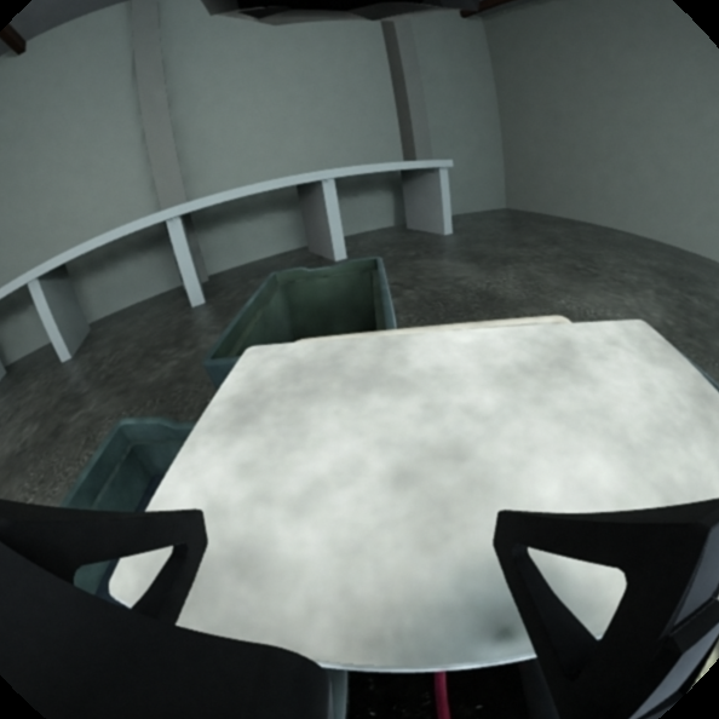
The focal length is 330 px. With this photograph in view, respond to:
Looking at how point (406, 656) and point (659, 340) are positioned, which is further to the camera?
point (659, 340)

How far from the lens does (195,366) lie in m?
1.545

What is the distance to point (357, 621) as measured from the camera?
136mm

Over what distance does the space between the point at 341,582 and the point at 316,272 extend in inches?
41.80

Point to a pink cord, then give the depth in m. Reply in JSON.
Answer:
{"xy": [439, 686], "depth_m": 0.370}

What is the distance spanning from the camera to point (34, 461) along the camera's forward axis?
97.6cm

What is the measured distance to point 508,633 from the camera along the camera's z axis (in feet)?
0.375

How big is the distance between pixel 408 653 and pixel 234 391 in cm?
29.3

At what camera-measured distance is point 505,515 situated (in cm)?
9.0

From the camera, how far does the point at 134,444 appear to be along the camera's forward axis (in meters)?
0.478

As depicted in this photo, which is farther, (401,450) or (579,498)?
(401,450)

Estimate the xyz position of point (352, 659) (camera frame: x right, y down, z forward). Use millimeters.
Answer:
(-2, 151, 117)

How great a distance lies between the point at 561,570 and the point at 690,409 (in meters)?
0.222

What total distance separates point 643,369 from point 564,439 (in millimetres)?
159

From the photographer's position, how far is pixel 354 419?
0.908 ft

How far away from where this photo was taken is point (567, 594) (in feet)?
0.401

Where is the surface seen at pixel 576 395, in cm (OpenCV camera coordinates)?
(19.8, 3.3, 25.4)

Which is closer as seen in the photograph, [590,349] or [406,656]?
[406,656]
